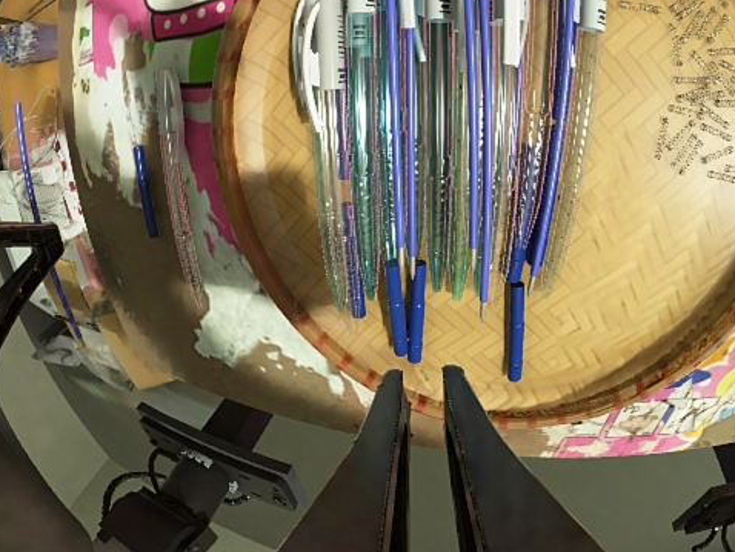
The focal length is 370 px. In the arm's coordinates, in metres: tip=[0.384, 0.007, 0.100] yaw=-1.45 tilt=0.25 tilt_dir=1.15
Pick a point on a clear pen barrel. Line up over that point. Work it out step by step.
Clear pen barrel: at (412, 19)
Going straight down, the gripper lands at: (448, 266)
Offset right in the picture ≈ -0.007 m
Offset up in the picture ≈ 0.100 m
Picture right, in the arm's axes = (cos(yaw), sin(yaw)) = (cos(-1.45), sin(-1.45)) = (0.121, -0.993)
Picture up, in the arm's axes = (-sin(yaw), cos(yaw)) = (0.993, 0.121)
Move = offset right × picture right + offset up × picture up = -0.007 × (0.121, -0.993) + 0.100 × (0.993, 0.121) = (0.098, 0.019) m
Goal = tip + move = (0.384, 0.007) + (0.098, 0.019) = (0.482, 0.026) m
Length of the move = √(0.098² + 0.019²) = 0.100 m
Lined up already (within 0.02 m)? 0.100 ≥ 0.02, so no
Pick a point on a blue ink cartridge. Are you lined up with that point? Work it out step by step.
Blue ink cartridge: at (483, 5)
Going straight down, the gripper lands at: (448, 266)
Offset right in the picture ≈ 0.017 m
Offset up in the picture ≈ 0.102 m
Picture right, in the arm's axes = (cos(yaw), sin(yaw)) = (cos(-1.45), sin(-1.45)) = (0.121, -0.993)
Picture up, in the arm's axes = (-sin(yaw), cos(yaw)) = (0.993, 0.121)
Move = offset right × picture right + offset up × picture up = 0.017 × (0.121, -0.993) + 0.102 × (0.993, 0.121) = (0.103, -0.005) m
Goal = tip + move = (0.384, 0.007) + (0.103, -0.005) = (0.487, 0.002) m
Length of the move = √(0.103² + (-0.005)²) = 0.103 m
Lined up (within 0.02 m)? 0.103 ≥ 0.02, so no
